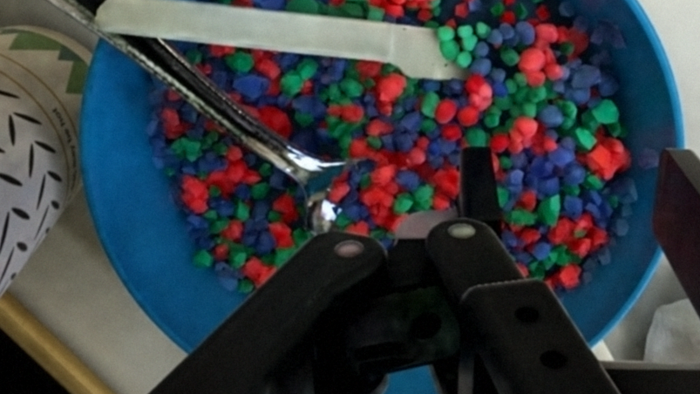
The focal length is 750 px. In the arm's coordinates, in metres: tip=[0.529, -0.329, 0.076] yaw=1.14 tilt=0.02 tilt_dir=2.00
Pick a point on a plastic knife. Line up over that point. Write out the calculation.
Plastic knife: at (294, 28)
Spot straight below the gripper: (534, 100)
Gap right in the image ≈ -0.070 m
Gap up in the image ≈ 0.025 m
Image right, in the arm's axes = (cos(yaw), sin(yaw)) = (cos(1.14), sin(1.14)) = (0.418, 0.909)
Image up, in the arm's axes = (-sin(yaw), cos(yaw)) = (-0.909, 0.418)
Move = gap right * image right + gap up * image up = -0.070 * (0.418, 0.909) + 0.025 * (-0.909, 0.418) = (-0.052, -0.053) m
Target = tip + move = (0.529, -0.329) + (-0.052, -0.053) = (0.477, -0.382) m
Distance to move = sqrt((-0.052)^2 + (-0.053)^2) = 0.074 m
Lined up already (within 0.02 m)? 0.074 >= 0.02, so no
